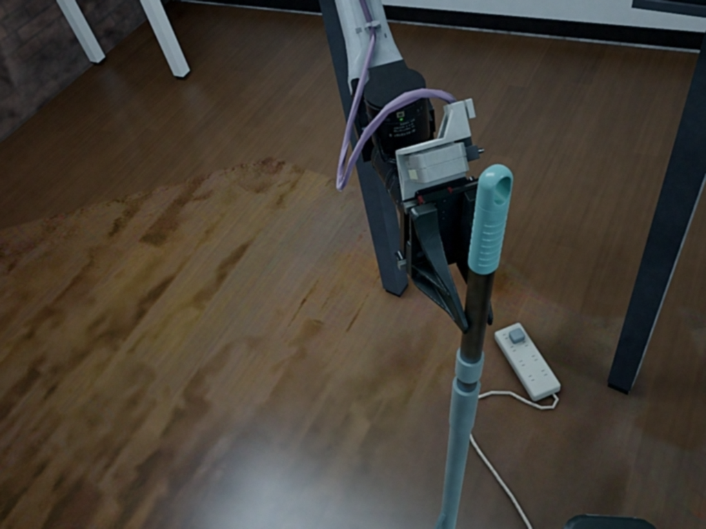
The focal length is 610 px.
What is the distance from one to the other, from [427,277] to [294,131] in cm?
181.5

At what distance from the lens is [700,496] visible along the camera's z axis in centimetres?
126.0

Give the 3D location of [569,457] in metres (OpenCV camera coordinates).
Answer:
(0.478, 0.425, 1.356)

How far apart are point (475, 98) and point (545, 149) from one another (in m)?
0.370

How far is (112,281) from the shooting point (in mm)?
1952

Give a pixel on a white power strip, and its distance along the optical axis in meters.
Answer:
[513, 336], 1.508 meters

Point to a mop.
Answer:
(485, 270)

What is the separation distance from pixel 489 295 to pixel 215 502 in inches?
44.73

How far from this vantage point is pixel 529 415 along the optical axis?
1.433 metres

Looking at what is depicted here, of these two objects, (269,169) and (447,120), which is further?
(269,169)

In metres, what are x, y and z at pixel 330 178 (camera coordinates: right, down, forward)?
(-0.076, -0.294, 2.088)

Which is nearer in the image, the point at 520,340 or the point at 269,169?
the point at 520,340

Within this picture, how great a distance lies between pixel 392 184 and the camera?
60.1 cm

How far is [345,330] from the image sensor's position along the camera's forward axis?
5.496 feet

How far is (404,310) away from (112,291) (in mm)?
926

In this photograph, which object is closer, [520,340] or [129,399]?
[520,340]

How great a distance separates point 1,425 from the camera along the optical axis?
65.80 inches

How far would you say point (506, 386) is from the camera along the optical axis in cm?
149.0

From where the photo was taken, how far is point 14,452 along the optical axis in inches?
63.33
